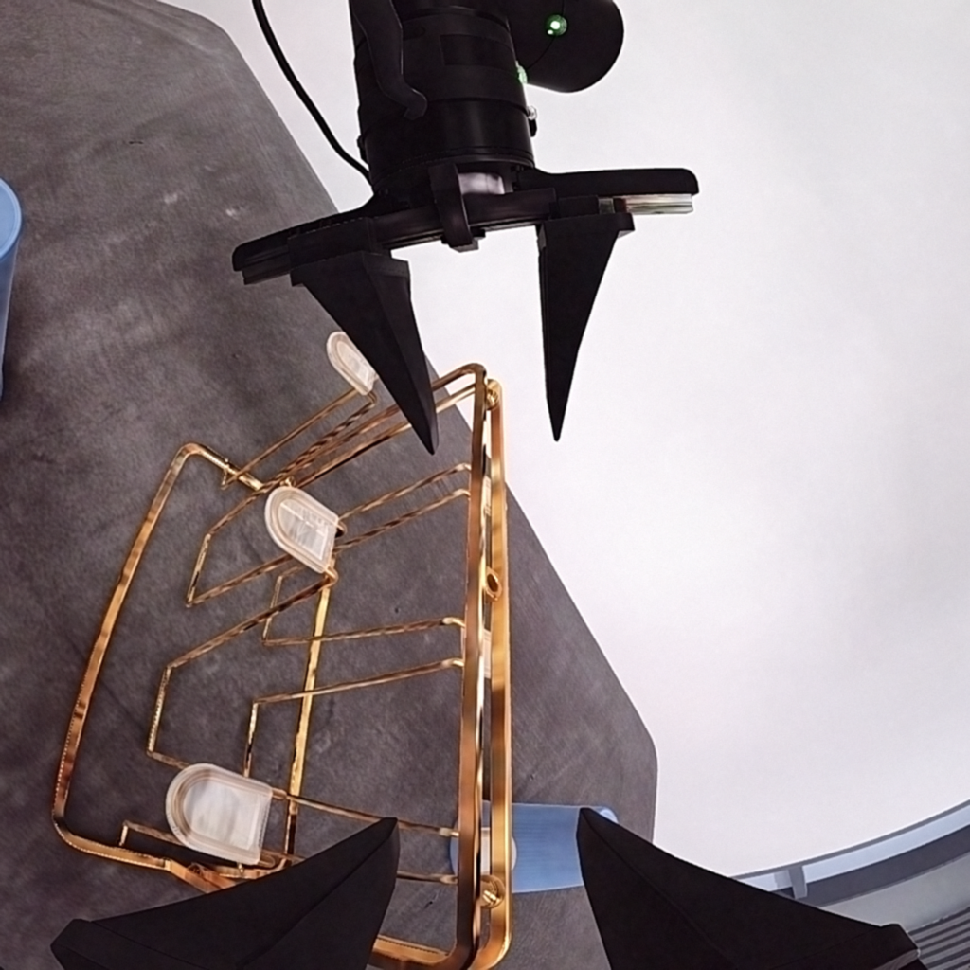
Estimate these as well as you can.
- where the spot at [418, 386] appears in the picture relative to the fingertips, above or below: Above.
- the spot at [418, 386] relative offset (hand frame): 23 mm left / 119 mm up / 70 mm forward.
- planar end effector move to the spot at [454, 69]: 9 mm left / 207 mm up.
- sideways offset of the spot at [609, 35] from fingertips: 54 mm right.
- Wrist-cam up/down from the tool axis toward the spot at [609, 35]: Up.
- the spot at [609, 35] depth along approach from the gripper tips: 43 mm.
